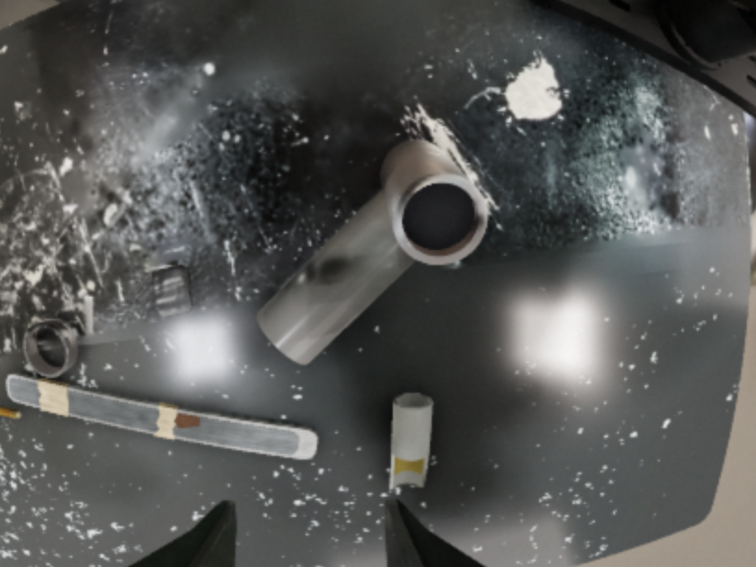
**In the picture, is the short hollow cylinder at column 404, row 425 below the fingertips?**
no

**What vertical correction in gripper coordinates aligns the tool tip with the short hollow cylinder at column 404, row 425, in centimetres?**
2.2 cm up

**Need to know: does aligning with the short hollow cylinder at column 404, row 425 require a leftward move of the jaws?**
no

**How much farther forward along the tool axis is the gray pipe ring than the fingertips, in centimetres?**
8.7 cm

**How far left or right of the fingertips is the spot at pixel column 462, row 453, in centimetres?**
8.6 cm to the right

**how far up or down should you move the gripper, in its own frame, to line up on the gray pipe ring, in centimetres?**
4.8 cm up

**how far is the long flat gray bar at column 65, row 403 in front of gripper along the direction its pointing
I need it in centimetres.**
9.7 cm

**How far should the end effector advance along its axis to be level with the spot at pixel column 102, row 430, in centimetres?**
10.7 cm

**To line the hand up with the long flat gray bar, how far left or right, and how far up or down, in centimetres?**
15.1 cm to the left / 2.5 cm up

